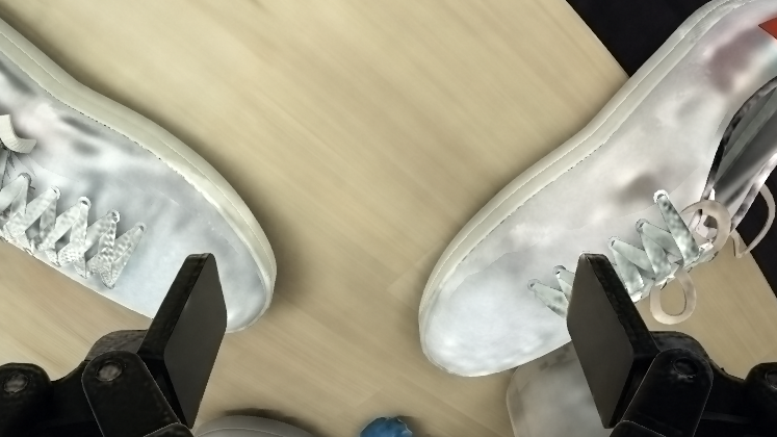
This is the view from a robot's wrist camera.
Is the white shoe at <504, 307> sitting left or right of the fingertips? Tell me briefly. Right, no doubt.
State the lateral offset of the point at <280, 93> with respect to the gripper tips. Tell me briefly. For the point at <280, 93>: 4.7 cm to the left.
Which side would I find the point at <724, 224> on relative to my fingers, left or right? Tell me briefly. Right, I think.
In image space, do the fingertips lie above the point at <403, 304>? Yes.
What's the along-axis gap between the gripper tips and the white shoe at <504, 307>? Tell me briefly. 7.0 cm forward.
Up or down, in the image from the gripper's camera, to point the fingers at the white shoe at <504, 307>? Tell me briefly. Camera frame says down.
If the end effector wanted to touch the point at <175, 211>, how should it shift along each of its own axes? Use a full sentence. Shift 8.8 cm to the left, 2.3 cm down and 7.0 cm forward.
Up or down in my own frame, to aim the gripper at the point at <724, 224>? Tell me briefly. The gripper should go down.
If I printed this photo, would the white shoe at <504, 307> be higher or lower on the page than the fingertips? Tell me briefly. The white shoe at <504, 307> is lower in the photo.
